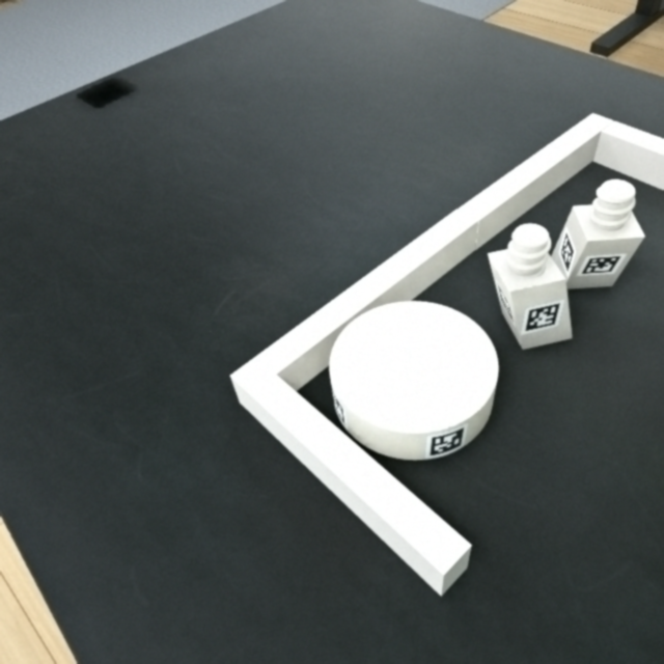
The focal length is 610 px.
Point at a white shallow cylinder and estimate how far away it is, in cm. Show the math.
Pixel: (431, 362)
Edge pixels: (331, 380), (496, 380)
Size in the image = 496 - 331 = 165 px
True size ≈ 9.5 cm
Depth = focal length · true size / size in the image = 610 · 9.5 / 165 = 35.1 cm
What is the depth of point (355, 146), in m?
0.577
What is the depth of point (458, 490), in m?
0.341
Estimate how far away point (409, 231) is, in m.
0.489
